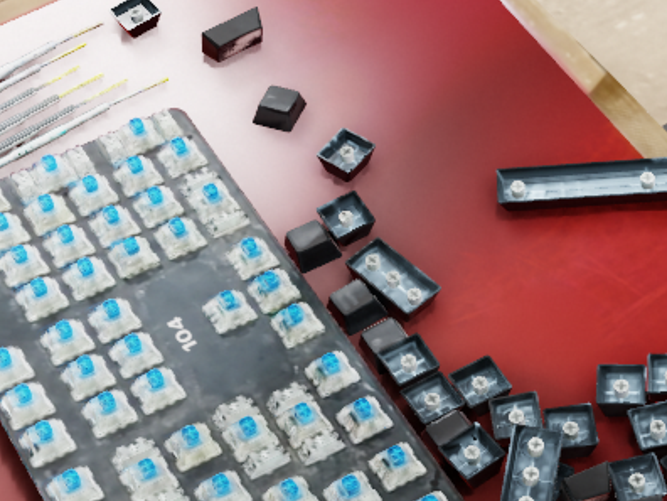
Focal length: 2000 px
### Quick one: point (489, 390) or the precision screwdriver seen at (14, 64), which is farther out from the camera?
The precision screwdriver seen at (14, 64).

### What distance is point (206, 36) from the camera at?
85.3 cm.

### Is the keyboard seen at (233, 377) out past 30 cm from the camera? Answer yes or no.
Yes.

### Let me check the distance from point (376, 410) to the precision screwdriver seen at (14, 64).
26.0 cm.

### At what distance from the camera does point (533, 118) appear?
82.3 cm.

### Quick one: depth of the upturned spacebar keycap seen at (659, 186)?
78.6 cm.

